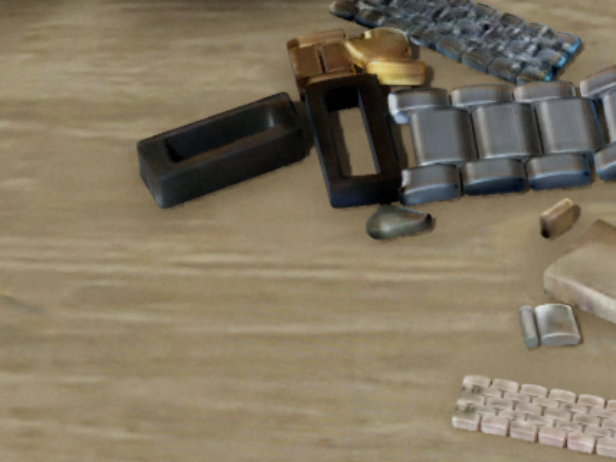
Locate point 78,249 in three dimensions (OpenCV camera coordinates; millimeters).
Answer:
(-35, 3, 540)

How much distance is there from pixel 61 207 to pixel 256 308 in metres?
0.039

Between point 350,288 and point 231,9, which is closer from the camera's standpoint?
point 350,288

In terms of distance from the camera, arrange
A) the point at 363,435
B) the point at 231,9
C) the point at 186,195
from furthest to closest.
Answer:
the point at 231,9 → the point at 186,195 → the point at 363,435

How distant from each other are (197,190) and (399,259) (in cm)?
3.5

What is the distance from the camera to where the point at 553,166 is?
542 mm

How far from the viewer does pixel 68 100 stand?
0.567 meters

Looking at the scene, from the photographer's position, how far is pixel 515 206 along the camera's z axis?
542 millimetres

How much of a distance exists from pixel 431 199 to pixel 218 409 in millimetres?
53

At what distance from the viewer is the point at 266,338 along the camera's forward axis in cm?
52.3

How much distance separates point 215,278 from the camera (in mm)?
533

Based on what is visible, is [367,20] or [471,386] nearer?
[471,386]

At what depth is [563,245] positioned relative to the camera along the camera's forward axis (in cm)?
53.4

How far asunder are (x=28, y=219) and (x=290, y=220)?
0.133ft

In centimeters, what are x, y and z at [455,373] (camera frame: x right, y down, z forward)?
(2.1, 2.1, 51.5)

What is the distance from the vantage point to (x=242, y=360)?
0.519m

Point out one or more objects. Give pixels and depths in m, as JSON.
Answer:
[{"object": "black strap keeper", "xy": [186, 171], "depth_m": 0.542}, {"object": "small grey teardrop fragment", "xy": [385, 225], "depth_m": 0.536}]

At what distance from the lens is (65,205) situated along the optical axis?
548 millimetres
